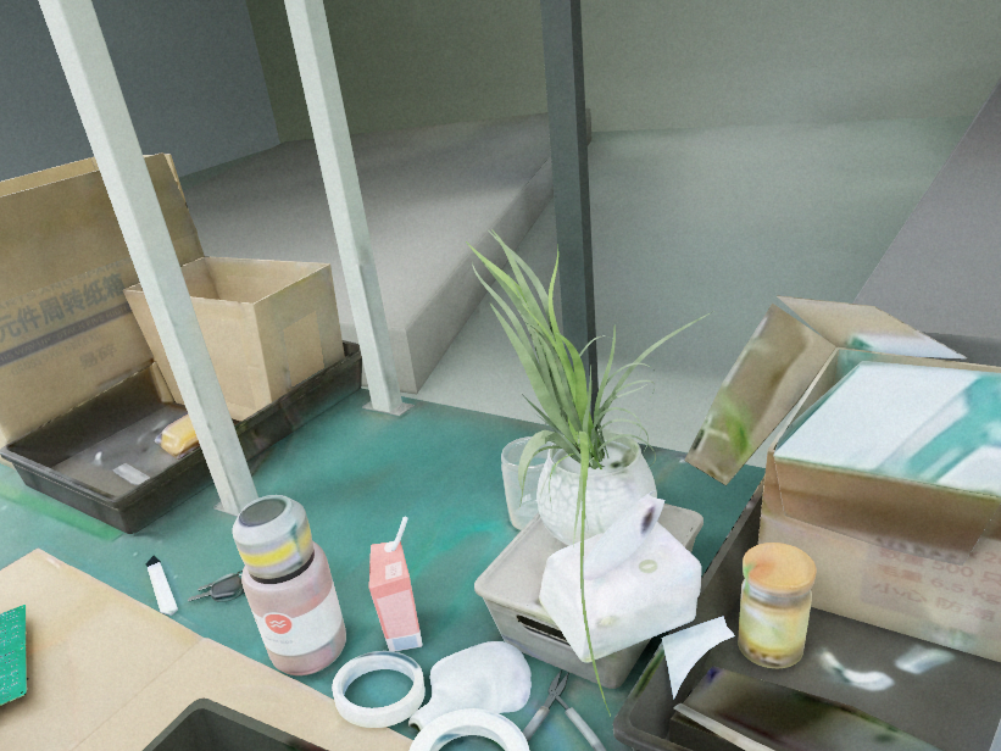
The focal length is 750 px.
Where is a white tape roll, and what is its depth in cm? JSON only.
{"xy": [366, 718], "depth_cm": 74.9}
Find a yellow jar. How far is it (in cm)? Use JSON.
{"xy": [768, 621], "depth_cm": 71.9}
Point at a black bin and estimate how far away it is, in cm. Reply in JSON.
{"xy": [131, 418], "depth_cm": 145.5}
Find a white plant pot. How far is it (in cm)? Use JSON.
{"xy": [611, 483], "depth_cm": 76.1}
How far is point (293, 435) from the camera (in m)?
1.333
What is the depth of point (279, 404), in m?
1.282
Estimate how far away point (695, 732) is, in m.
0.669
